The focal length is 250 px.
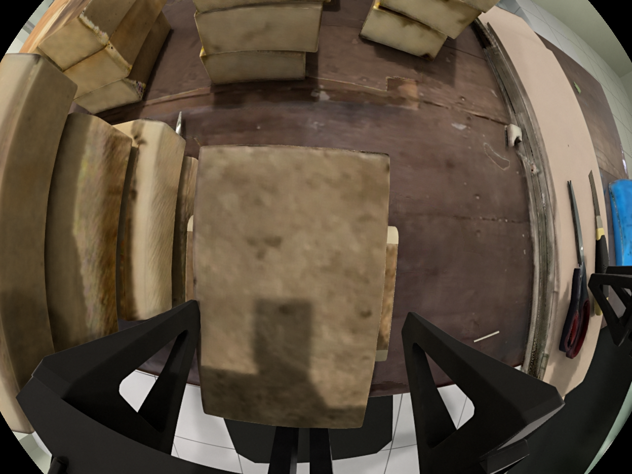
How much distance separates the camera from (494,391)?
44 mm

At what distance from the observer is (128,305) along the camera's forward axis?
0.110 meters

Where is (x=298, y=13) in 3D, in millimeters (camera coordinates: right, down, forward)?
(-12, -157, 124)

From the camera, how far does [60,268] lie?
0.065 metres

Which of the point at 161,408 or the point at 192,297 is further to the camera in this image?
the point at 192,297

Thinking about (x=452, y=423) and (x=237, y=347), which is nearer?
(x=452, y=423)

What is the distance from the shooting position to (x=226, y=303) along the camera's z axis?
10.8 cm

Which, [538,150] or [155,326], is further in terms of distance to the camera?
[538,150]

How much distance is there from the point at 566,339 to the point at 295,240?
32.3 cm

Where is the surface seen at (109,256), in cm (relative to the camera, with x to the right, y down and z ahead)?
(-10.5, 1.0, 9.6)

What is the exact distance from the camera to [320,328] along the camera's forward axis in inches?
4.29

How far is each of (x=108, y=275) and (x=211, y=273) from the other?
0.192ft

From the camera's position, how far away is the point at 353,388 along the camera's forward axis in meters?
0.108

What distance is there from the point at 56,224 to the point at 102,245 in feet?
0.093

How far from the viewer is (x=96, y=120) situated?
7.3 cm

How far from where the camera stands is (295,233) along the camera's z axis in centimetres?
11.0

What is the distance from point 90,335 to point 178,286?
0.092m

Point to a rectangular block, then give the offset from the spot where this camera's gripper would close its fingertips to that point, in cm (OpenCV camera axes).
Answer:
(257, 270), offset (-2.0, -2.3, 0.1)
